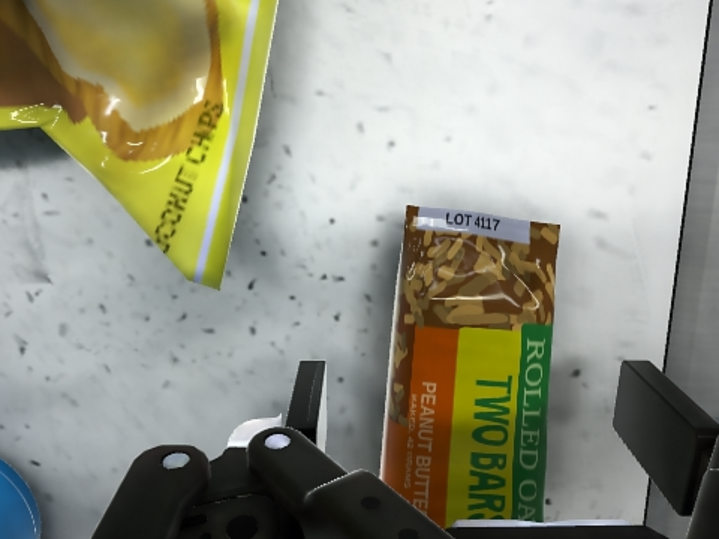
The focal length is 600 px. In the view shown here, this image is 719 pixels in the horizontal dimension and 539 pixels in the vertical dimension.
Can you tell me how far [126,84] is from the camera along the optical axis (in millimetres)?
122

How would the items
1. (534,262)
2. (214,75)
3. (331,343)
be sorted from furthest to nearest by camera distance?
(331,343)
(534,262)
(214,75)

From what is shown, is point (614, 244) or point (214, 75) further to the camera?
point (614, 244)

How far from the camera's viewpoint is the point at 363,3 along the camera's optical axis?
0.501 feet

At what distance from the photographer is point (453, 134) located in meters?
0.161

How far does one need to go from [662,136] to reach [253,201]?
111mm

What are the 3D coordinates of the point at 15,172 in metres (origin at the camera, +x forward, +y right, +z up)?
(0.163, -0.092, 0.026)

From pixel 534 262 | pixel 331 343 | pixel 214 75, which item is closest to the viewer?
pixel 214 75

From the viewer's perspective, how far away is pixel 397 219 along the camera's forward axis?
0.166 metres

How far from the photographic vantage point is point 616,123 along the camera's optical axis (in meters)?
0.160

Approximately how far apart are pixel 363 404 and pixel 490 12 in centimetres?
11.4

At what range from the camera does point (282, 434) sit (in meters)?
0.118

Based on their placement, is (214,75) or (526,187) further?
(526,187)

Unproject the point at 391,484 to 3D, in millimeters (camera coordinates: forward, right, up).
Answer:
(165, 9, -59)

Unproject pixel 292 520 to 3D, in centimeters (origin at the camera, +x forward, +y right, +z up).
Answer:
(11.5, -1.3, -4.8)

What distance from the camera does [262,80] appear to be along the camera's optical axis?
133 mm

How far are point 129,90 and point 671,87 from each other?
134 mm

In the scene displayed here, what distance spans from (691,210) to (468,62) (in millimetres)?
74

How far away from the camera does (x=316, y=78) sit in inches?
6.18

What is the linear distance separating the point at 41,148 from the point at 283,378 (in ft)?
0.299

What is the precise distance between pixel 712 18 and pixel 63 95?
0.158 metres

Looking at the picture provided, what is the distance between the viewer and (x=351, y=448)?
184mm
